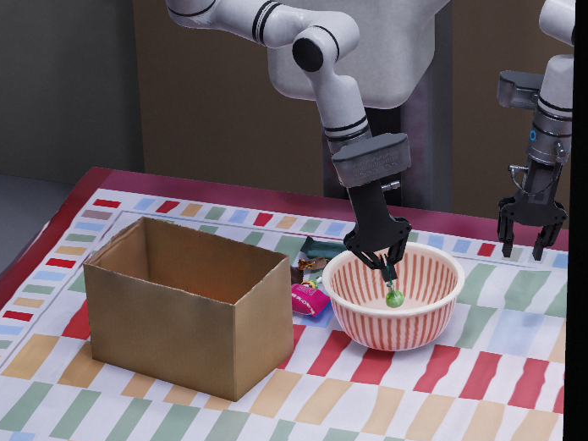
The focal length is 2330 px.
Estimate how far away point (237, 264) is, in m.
3.111
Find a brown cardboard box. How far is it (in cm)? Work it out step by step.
Position in the image: (203, 350)
Endpoints: (84, 279), (293, 337)
Size in pixels = √((293 − 84)² + (337 − 279)²) = 217 px
Actual size ≈ 28.6 cm
Depth = focal length × actual size ÷ size in pixels = 2330 × 28.6 ÷ 217 = 307.1 cm
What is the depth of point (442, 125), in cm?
353.1
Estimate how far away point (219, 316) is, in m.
2.967
